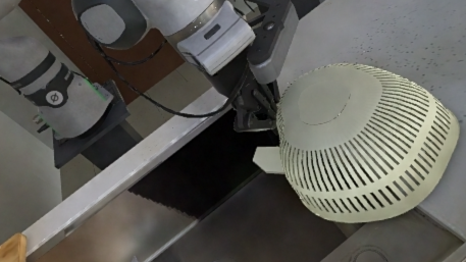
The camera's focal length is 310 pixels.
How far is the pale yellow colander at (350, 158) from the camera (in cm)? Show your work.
Physical size ≈ 19.9 cm
Opposite edges: (321, 217), (393, 73)
Size in the image = √((393 - 321)² + (217 - 73)²) = 161 px
Distance from the camera = focal length · physical size / size in the image = 310 · 19.9 / 161 = 38.3 cm
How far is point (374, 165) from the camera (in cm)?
34.0
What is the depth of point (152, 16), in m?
0.351
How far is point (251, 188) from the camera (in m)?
0.758
